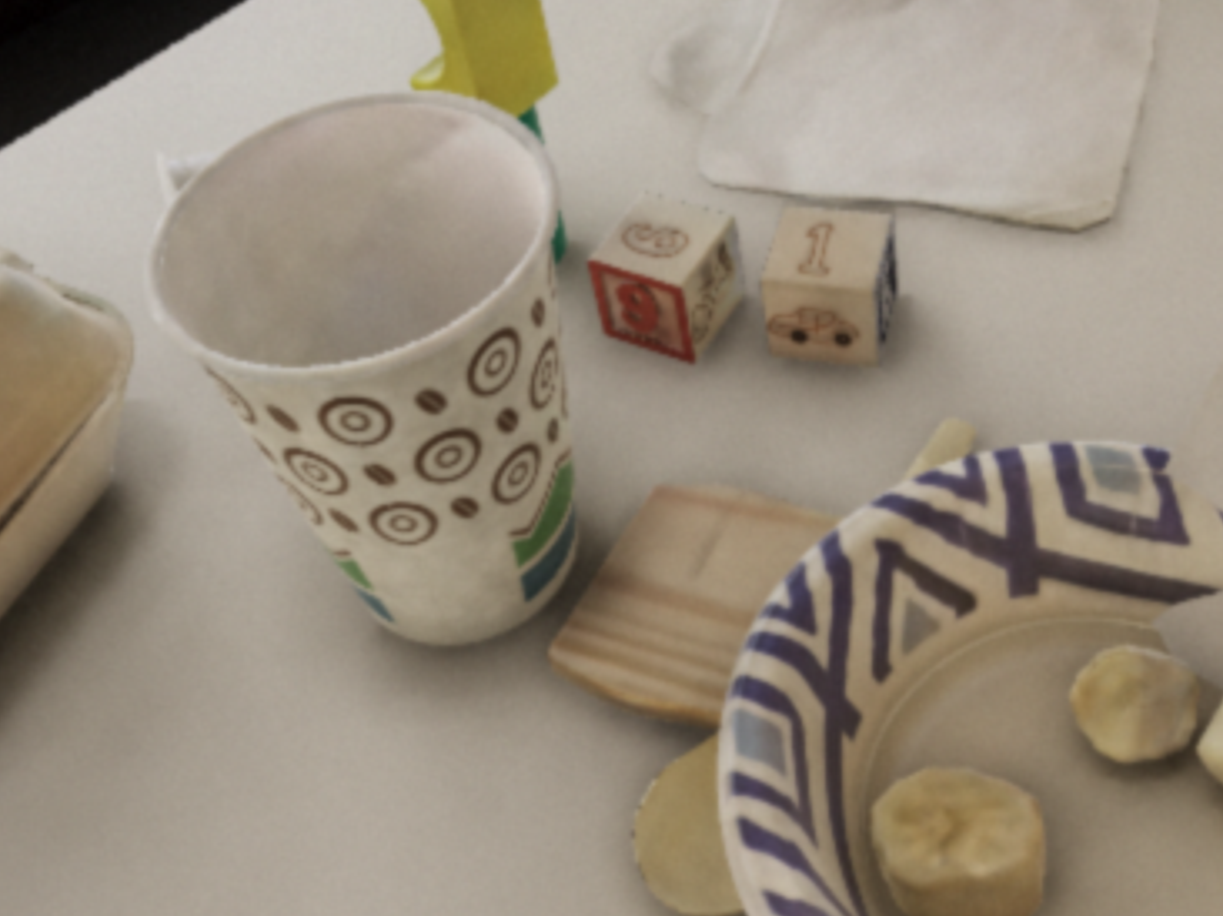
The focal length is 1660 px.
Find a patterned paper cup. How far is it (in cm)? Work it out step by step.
Position in the image: (395, 235)
Endpoints: (267, 124), (577, 540)
Size in the image = √((577 - 267)² + (540 - 124)²) = 519 px
Physical size ≈ 12.5 cm
Depth = focal length · physical size / size in the image = 1660 · 12.5 / 519 = 40.0 cm
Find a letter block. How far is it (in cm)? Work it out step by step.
Position in the image: (696, 279)
Endpoints: (642, 347), (690, 204)
Size in the image = √((690 - 642)² + (347 - 204)²) = 151 px
Physical size ≈ 4.2 cm
Depth = focal length · physical size / size in the image = 1660 · 4.2 / 151 = 46.2 cm
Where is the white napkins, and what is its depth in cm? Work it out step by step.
Position in the image: (870, 45)
Endpoints: (749, 60), (1139, 111)
Size in the image = √((1139 - 749)² + (111 - 60)²) = 393 px
Physical size ≈ 12.3 cm
Depth = focal length · physical size / size in the image = 1660 · 12.3 / 393 = 52.0 cm
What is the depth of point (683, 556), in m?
0.402
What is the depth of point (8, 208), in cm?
56.6
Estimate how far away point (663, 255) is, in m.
0.447
